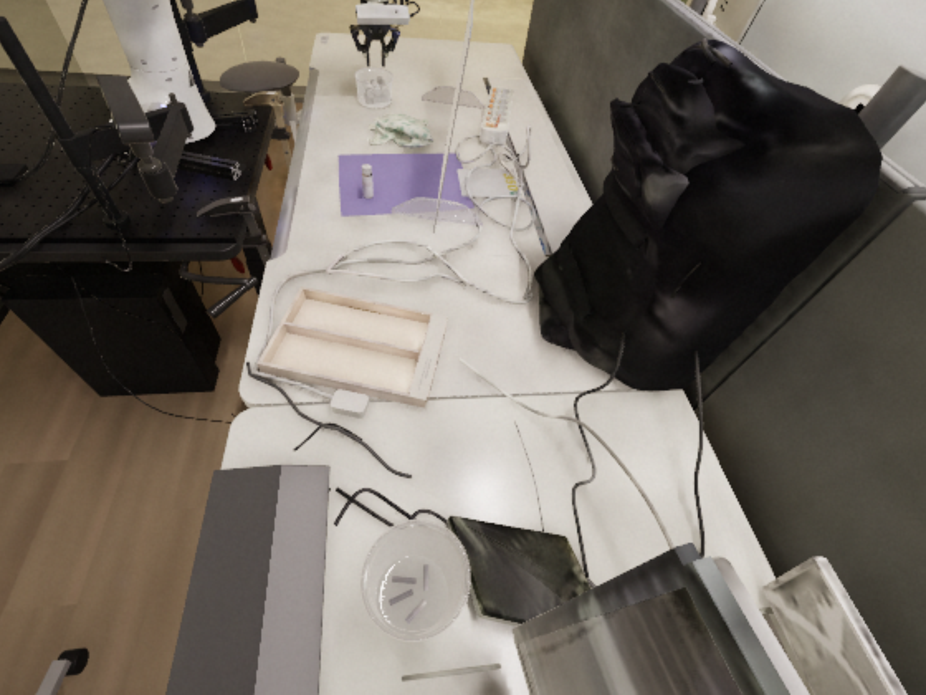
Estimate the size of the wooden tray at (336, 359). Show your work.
Real size ≈ 28.4 cm
Edges: (277, 327), (437, 362)
Size in pixels = √((437 − 277)² + (362 − 327)²) = 164 px
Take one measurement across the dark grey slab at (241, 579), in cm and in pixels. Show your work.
Real size ≈ 14.8 cm
Edges: (190, 577), (323, 583)
Size in pixels = √((323 − 190)² + (583 − 577)²) = 133 px
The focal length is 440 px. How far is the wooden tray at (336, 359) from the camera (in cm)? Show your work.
Distance from the camera = focal length × real size / size in pixels = 440 × 28.4 / 164 = 76.2 cm
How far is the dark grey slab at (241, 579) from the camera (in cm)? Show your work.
Distance from the camera = focal length × real size / size in pixels = 440 × 14.8 / 133 = 49.0 cm
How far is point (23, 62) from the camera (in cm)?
64.0
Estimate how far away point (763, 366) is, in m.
0.669
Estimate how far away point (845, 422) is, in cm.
54.8
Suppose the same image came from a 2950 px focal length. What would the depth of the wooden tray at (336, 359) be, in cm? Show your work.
Distance from the camera = focal length × real size / size in pixels = 2950 × 28.4 / 164 = 510.9 cm
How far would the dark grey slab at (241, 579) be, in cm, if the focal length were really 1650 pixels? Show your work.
Distance from the camera = focal length × real size / size in pixels = 1650 × 14.8 / 133 = 183.6 cm
